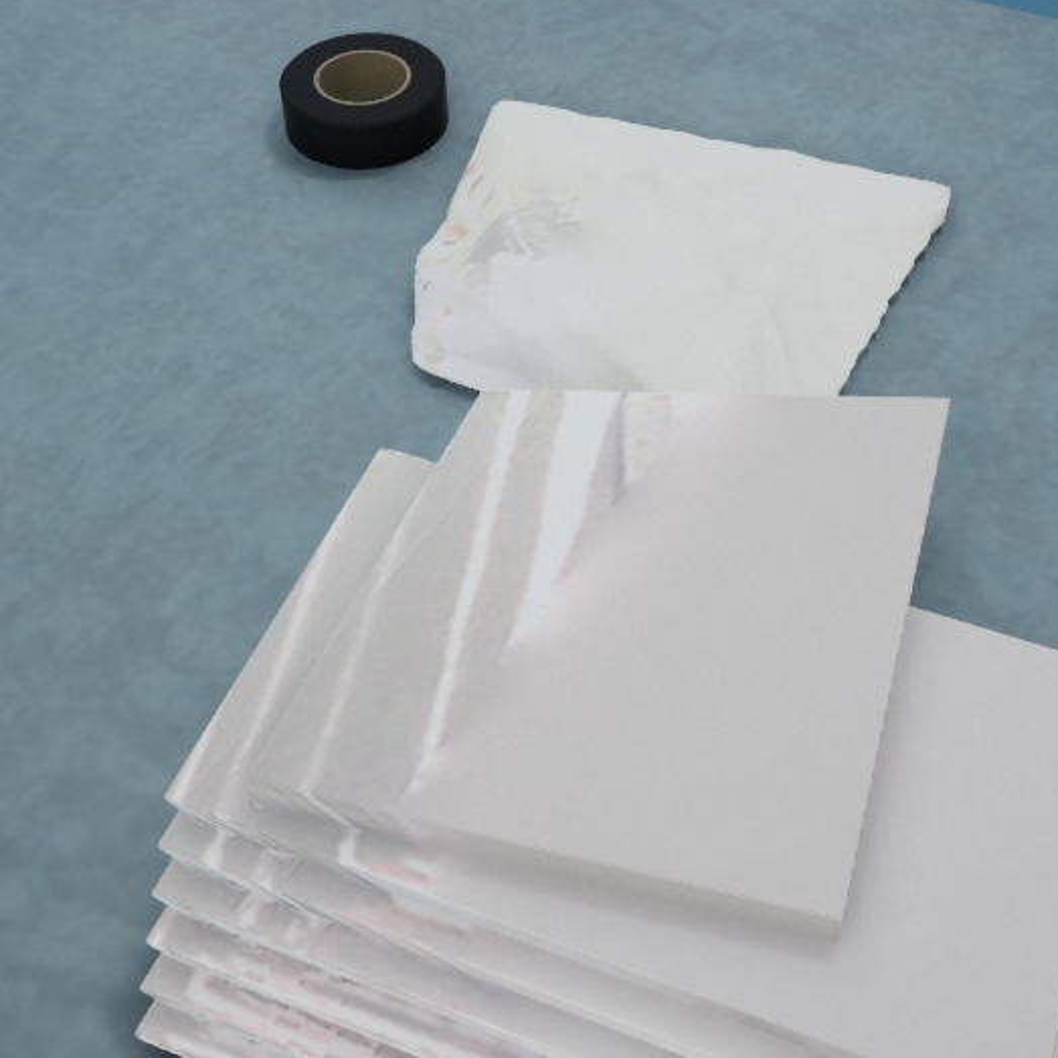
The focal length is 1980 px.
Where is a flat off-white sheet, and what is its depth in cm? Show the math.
Location: (549, 296)
Opposite edges: (437, 233), (881, 315)
Span in the image = √((881 - 437)² + (315 - 233)²) = 452 px
Actual span ≈ 15.0 cm
Distance from the camera = focal length × actual span / span in the image = 1980 × 15.0 / 452 = 65.7 cm
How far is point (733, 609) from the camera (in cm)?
47.4
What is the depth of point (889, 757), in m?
0.454
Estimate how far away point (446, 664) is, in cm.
46.2
